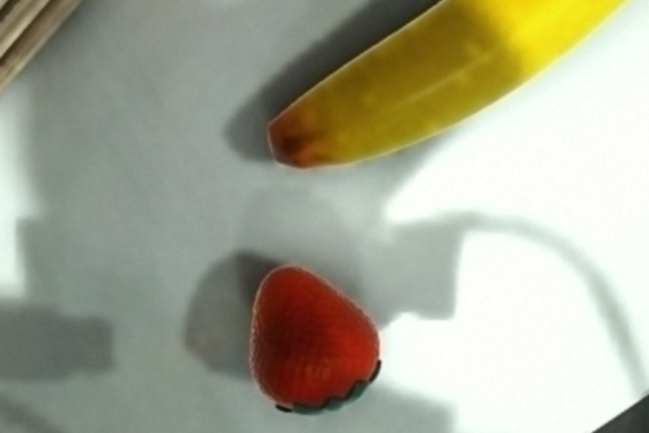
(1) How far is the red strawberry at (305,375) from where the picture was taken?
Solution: The camera is 7.0 inches from the red strawberry at (305,375).
